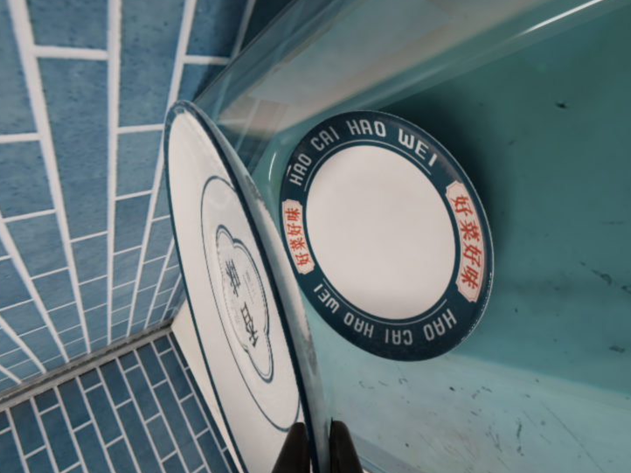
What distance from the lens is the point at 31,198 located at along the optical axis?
0.828ft

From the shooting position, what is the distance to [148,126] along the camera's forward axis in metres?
0.255

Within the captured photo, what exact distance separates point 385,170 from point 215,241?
0.390 feet

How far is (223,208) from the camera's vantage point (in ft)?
0.475

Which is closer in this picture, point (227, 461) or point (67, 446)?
point (67, 446)

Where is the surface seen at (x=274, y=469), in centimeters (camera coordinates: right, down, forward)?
(-0.9, 5.3, 7.3)

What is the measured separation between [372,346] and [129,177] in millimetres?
260

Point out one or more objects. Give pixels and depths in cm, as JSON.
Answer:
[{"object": "white plate", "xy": [239, 323], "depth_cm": 16.5}]

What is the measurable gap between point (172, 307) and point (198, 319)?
0.637 metres

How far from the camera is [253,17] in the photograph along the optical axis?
8.81 inches

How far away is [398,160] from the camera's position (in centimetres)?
20.6

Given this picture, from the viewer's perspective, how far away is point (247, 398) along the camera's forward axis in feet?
0.587

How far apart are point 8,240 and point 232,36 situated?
0.856 ft

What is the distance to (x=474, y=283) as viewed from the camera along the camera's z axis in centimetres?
18.4

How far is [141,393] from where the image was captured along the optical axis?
766 millimetres

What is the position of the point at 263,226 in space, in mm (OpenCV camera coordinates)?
(-11, -2, 72)

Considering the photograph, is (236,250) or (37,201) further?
(37,201)

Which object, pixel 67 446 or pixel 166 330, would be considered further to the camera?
pixel 166 330
